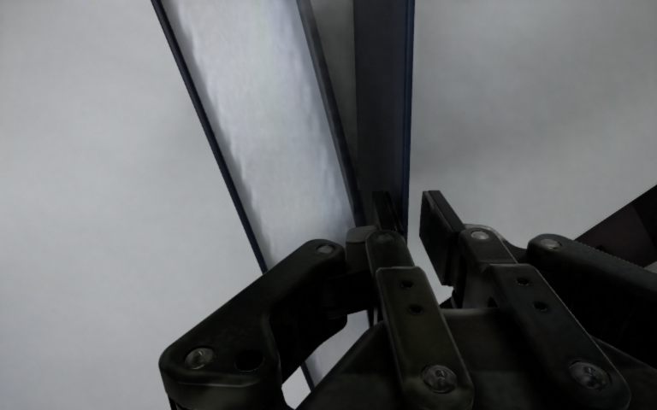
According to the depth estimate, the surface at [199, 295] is 45.9 cm from the camera.
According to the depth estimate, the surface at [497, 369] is 7.8 cm from the camera.
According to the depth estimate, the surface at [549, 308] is 8.4 cm from the camera.
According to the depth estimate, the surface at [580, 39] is 34.6 cm from the camera.
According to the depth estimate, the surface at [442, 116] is 37.4 cm from the camera.
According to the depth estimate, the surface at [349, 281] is 11.7 cm from the camera.
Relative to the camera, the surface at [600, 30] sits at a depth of 34.3 cm.
